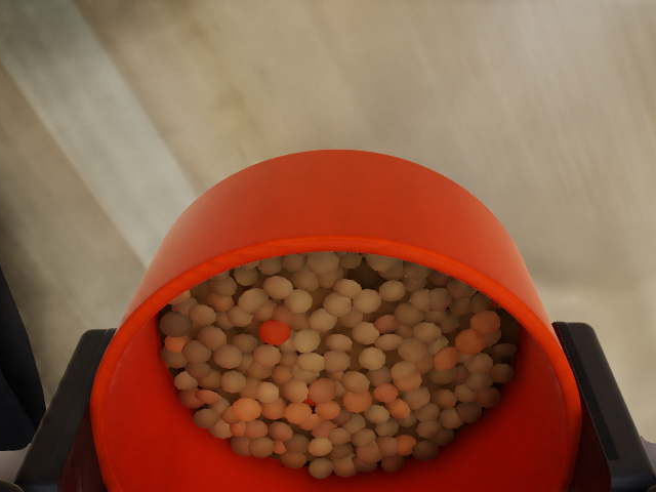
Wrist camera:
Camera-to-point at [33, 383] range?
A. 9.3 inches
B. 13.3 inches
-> A.
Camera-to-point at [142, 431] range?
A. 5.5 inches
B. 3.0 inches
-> A.
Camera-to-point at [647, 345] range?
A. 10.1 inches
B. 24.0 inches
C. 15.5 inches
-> A.
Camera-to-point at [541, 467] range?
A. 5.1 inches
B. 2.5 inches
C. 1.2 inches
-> A.
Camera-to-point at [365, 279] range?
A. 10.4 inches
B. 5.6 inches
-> B.
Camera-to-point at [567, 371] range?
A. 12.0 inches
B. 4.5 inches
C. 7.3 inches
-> B.
